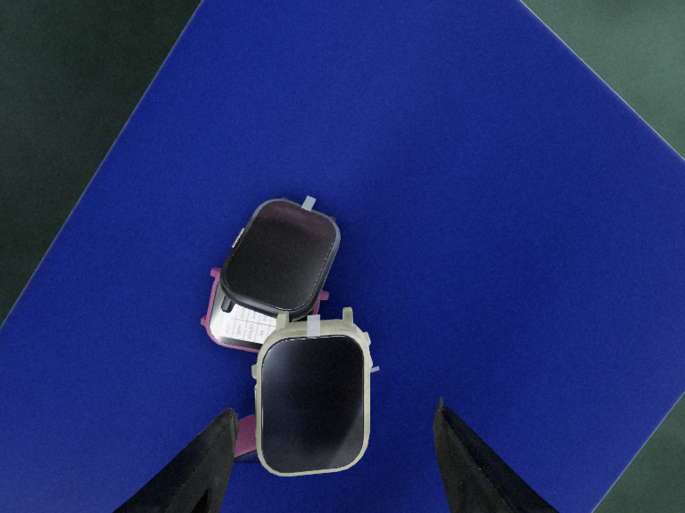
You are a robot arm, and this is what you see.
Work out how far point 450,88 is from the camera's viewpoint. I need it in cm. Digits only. 13
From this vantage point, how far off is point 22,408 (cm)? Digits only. 13
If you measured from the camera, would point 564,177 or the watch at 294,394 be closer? watch at 294,394
